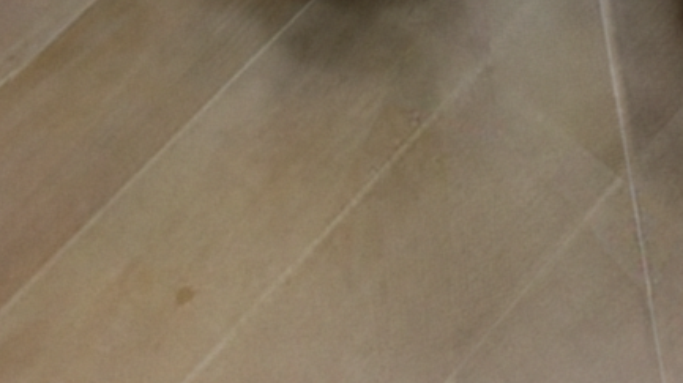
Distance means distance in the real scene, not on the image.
[INFO] dist pixel (619, 311) to pixel (663, 229): 73 millimetres.
[INFO] depth reading for pixel (328, 57): 883 millimetres.
[INFO] camera range to pixel (234, 238): 832 millimetres.
[INFO] distance camera to pixel (663, 229): 826 millimetres.
[INFO] pixel (289, 144) camera depth: 858 millimetres.
